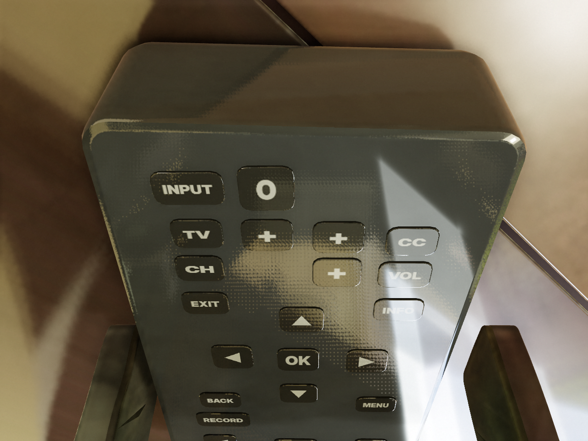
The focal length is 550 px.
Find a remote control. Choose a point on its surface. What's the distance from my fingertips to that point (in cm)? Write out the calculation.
Where the fingertips would meet: pixel (310, 321), depth ≈ 12.4 cm
Remote control: pixel (275, 254), depth ≈ 8.1 cm
Forward = object depth - fingertip depth = 8.1 - 12.4 = -4.3 cm
Right of the fingertips ≈ -0.7 cm
Down from the fingertips ≈ -1.8 cm
Distance = √(forward² + right² + down²) = √((-4.3)² + (-0.7)² + (-1.8)²) = 4.7 cm
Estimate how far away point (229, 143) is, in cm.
6.8
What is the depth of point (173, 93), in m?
0.071
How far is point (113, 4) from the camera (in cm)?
8.2
